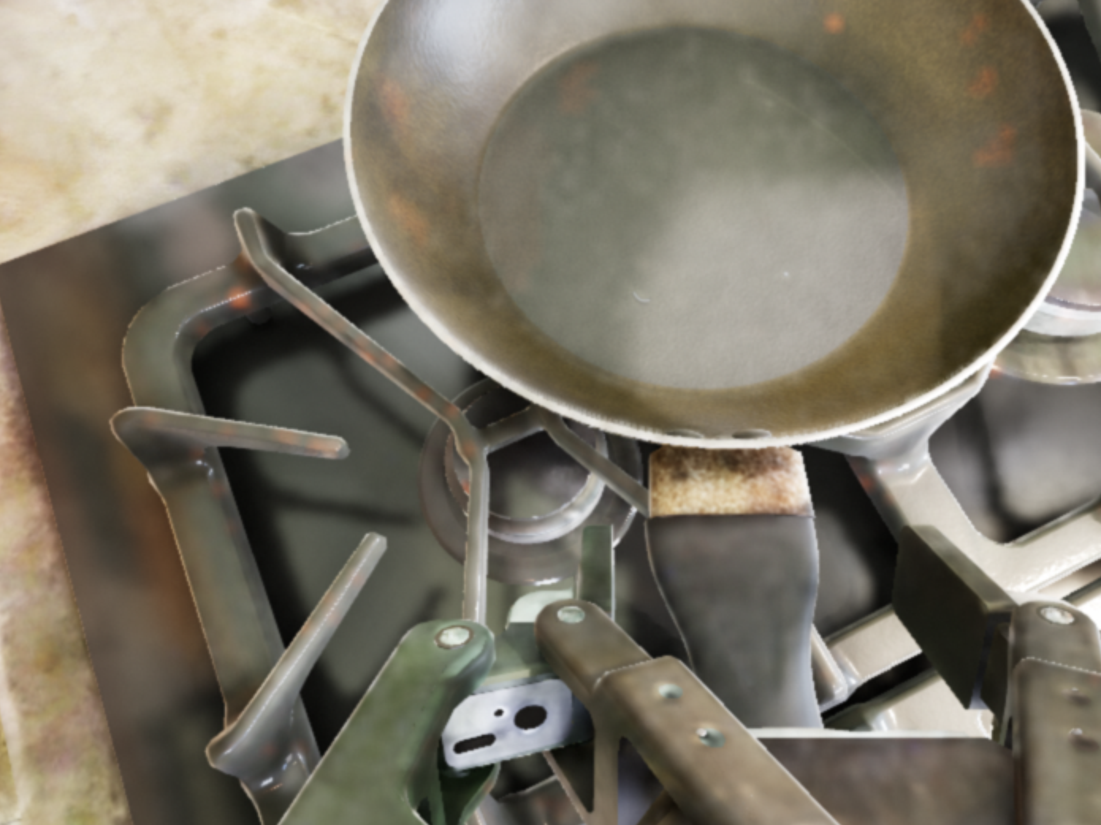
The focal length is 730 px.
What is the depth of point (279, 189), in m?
0.307
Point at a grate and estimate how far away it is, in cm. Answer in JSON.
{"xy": [217, 539], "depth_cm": 23.6}
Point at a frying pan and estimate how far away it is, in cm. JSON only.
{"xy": [748, 265], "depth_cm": 22.9}
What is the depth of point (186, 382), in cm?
25.7
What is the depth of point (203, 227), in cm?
30.2
